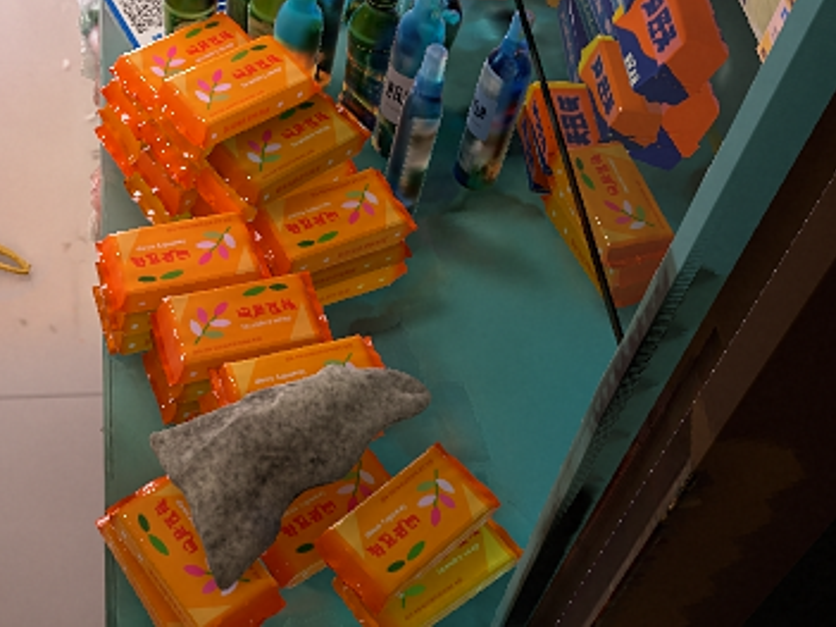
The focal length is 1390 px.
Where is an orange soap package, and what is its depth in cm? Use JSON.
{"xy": [189, 334], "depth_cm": 104.3}
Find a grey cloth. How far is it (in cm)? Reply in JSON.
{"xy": [317, 447], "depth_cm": 98.0}
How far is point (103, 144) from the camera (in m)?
1.252
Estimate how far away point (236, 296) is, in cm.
107.1
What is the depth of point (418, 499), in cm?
100.6
